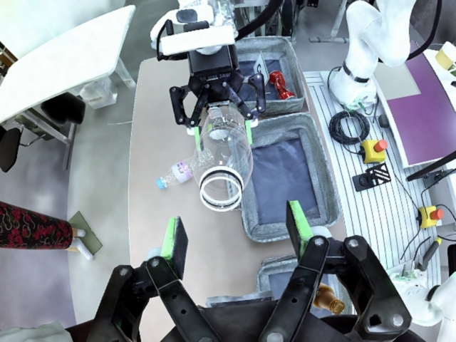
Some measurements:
1. Looking down the gripper's axis, how far ahead of the tips is the clear plastic bottle at (218, 137) (millimetres)?
106 millimeters
2. Is point (271, 121) less than 210 millimeters away from the gripper tips or not? Answer yes or no.
no
3. Operator question: is the clear plastic bottle at (218, 137) to the gripper's left in this view? Answer yes or no.
yes
